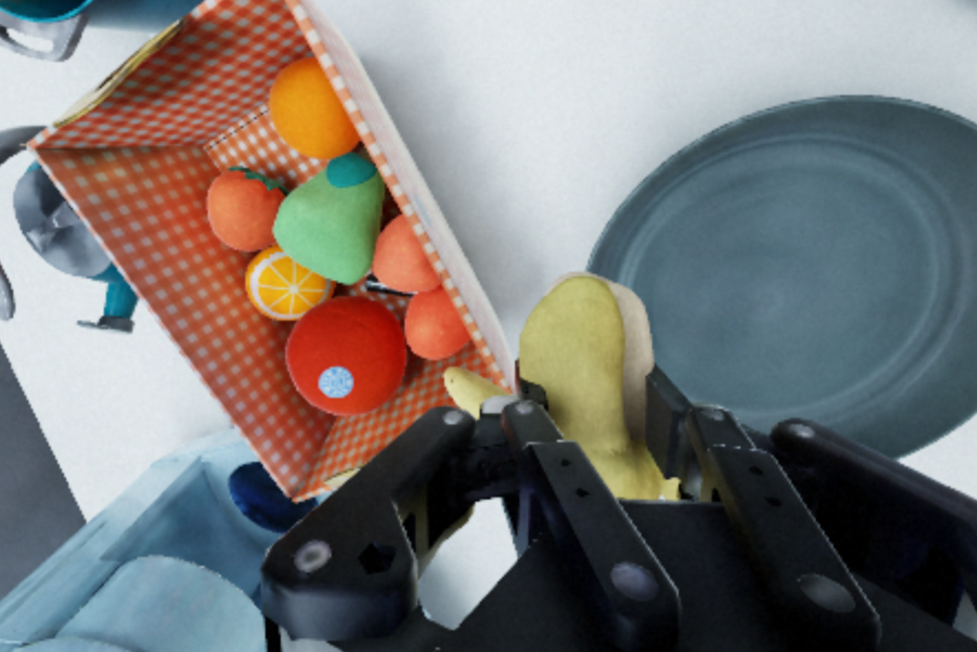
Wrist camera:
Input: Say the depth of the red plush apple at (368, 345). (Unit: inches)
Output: 11.6 inches
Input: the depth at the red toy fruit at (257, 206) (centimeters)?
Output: 28.6 centimeters
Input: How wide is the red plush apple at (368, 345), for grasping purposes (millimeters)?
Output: 77 millimeters
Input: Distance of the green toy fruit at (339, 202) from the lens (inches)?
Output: 10.8 inches
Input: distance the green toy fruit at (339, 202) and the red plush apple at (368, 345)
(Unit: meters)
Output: 0.092 meters
